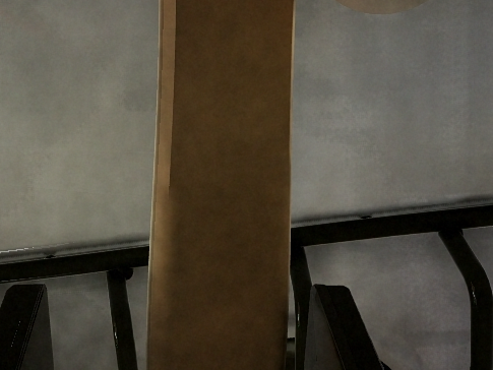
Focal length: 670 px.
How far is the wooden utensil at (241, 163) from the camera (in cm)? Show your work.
True span ≈ 2.2 cm
Opposite edges: (153, 161), (291, 165)
Span in the image = √((291 - 153)² + (165 - 161)²) = 138 px
Distance = focal length × true span / span in the image = 670 × 2.2 / 138 = 10.7 cm
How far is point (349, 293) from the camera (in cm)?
10.9
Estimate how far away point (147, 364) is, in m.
0.11
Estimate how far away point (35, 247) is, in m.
0.24
